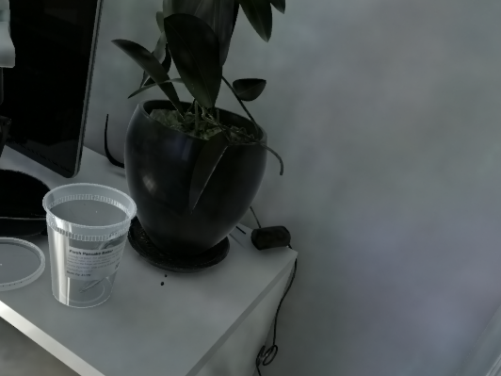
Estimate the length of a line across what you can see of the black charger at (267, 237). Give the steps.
Real size: about 7.8 cm
Opposite edges: (251, 238), (290, 237)
Apparent size = sqrt((290 - 251)^2 + (238 - 237)^2) = 39 px
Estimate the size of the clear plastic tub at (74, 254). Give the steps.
Real size: about 16.8 cm
Opposite edges: (86, 182), (100, 303)
Apparent size = sqrt((100 - 86)^2 + (303 - 182)^2) = 122 px
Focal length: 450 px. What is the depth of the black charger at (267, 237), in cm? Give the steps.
Depth = focal length * real size / apparent size = 450 * 7.8 / 39 = 90.0 cm
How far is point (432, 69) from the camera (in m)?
0.749
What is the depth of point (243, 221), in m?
1.002
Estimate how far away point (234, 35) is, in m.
0.884
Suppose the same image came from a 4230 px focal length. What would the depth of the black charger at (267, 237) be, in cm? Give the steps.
Depth = focal length * real size / apparent size = 4230 * 7.8 / 39 = 846.0 cm
